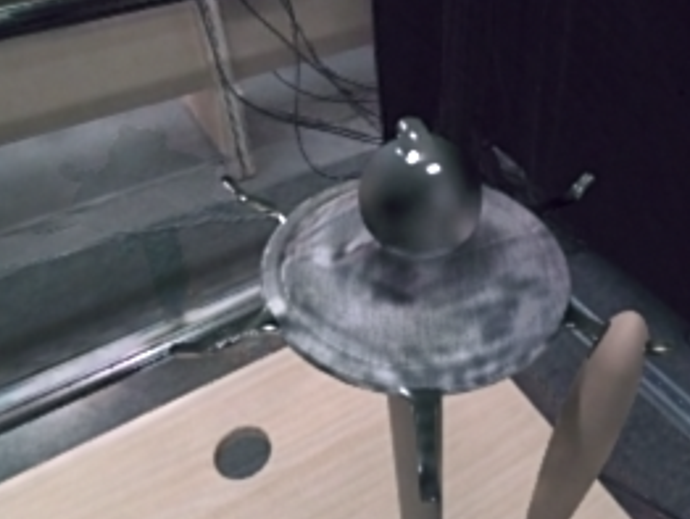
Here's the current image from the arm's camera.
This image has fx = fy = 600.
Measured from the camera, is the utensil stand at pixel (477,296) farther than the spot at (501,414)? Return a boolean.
false
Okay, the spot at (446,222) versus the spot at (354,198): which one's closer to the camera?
spot at (446,222)
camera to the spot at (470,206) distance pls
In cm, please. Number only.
14.4
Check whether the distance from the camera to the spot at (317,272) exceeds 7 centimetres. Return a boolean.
true
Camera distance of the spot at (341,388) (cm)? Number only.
60.6
